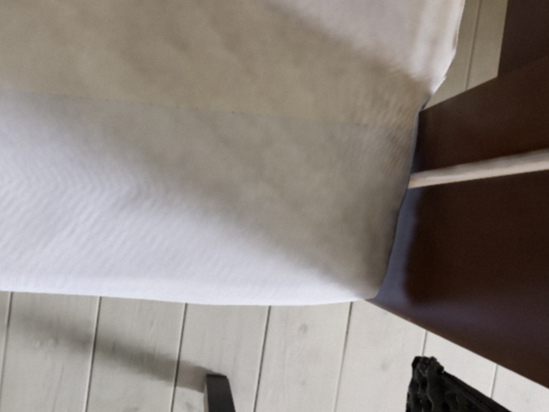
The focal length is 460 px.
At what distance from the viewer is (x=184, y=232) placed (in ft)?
1.167

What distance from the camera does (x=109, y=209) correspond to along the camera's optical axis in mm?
348

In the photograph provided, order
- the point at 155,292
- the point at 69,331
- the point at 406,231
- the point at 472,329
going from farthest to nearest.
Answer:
the point at 69,331
the point at 406,231
the point at 155,292
the point at 472,329

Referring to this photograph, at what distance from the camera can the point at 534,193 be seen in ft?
0.841

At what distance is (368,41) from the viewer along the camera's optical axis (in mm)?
402

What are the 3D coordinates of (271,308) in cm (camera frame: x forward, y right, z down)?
(86.5, -0.7, 19.4)

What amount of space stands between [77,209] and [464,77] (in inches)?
32.22

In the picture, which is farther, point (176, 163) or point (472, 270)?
point (176, 163)

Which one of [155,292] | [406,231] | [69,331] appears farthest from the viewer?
[69,331]

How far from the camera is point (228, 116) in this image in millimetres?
369

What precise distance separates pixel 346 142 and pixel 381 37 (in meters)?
0.095

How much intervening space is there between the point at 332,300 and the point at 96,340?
584 mm

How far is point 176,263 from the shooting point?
0.354 metres

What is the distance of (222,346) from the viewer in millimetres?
847

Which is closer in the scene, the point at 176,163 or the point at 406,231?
the point at 176,163

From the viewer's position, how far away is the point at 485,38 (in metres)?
0.950

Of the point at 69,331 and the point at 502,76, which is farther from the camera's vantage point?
the point at 69,331

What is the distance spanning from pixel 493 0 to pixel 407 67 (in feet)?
2.243

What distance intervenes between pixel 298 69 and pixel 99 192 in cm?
18.5

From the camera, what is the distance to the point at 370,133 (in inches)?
15.20

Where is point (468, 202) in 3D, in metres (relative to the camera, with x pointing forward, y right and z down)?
(0.312, 0.123, -0.001)

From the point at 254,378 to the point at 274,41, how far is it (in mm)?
657

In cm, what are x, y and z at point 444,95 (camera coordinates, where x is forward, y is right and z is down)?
(93.3, 31.7, -20.5)
